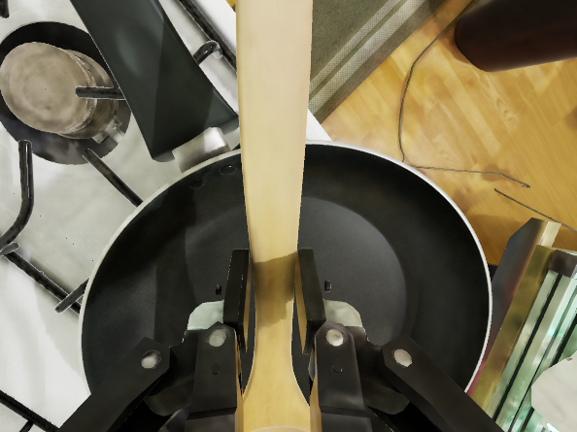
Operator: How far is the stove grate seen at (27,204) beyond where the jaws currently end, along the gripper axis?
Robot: 62 millimetres
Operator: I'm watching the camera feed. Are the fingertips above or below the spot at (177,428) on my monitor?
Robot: above
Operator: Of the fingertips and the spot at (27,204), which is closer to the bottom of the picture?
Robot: the fingertips
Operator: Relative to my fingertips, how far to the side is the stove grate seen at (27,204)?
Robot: left 158 millimetres
